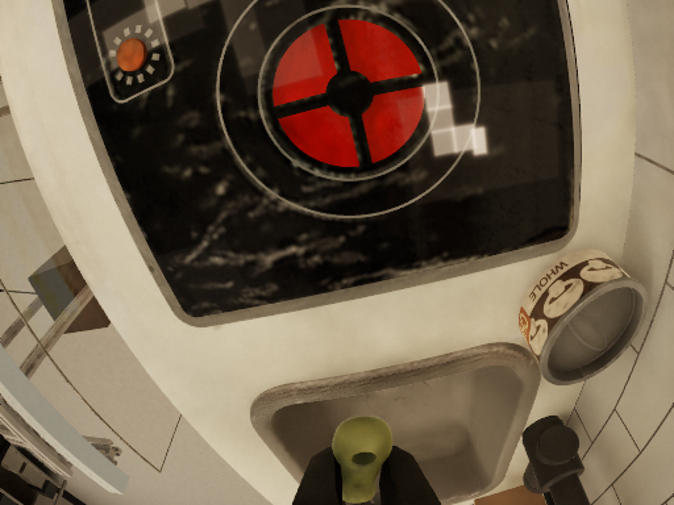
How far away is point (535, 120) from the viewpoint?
4.26 inches

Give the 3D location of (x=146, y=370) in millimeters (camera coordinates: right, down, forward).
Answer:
(-113, 70, 177)

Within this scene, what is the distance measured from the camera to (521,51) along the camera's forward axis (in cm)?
9.6

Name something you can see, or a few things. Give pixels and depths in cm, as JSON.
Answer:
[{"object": "can", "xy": [562, 325], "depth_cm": 12.1}]

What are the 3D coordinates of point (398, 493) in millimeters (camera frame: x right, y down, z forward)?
(21, 83, 99)

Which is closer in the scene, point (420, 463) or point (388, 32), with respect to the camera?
point (388, 32)

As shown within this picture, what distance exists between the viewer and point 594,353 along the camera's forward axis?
0.468 ft

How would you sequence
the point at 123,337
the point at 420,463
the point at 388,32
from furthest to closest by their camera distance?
the point at 420,463 > the point at 123,337 > the point at 388,32

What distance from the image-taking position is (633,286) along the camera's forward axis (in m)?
0.11

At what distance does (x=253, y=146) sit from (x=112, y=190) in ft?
0.21

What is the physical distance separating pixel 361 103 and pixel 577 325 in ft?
0.44

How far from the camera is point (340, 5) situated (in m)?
0.09

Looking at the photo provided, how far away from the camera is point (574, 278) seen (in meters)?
0.13

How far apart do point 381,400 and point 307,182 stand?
0.776ft

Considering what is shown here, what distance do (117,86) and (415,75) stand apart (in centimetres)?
10.7

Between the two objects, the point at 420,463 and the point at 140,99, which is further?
the point at 420,463

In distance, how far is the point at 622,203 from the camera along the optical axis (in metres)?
0.13

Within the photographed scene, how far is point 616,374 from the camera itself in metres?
0.15
